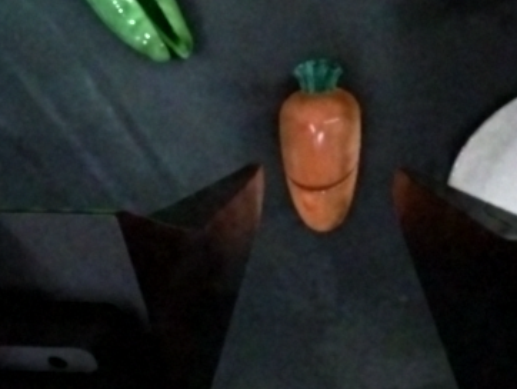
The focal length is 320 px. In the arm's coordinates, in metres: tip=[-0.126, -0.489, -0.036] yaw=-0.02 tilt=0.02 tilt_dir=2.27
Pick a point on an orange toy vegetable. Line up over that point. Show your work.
Orange toy vegetable: pixel (307, 125)
Going straight down, the gripper lands at: (326, 159)
Gap right in the image ≈ -0.008 m
Gap up in the image ≈ 0.014 m
Image right, in the arm's axes = (cos(yaw), sin(yaw)) = (cos(-0.02), sin(-0.02)) = (1.000, -0.020)
Image up, in the arm's axes = (-sin(yaw), cos(yaw)) = (0.020, 1.000)
Move = gap right · image right + gap up · image up = -0.008 · (1.000, -0.020) + 0.014 · (0.020, 1.000) = (-0.008, 0.014) m
Target = tip + move = (-0.126, -0.489) + (-0.008, 0.014) = (-0.134, -0.475) m
Distance to move = √((-0.008)² + 0.014²) = 0.016 m
Lined up before moving (within 0.02 m)? 0.016 < 0.02, so yes
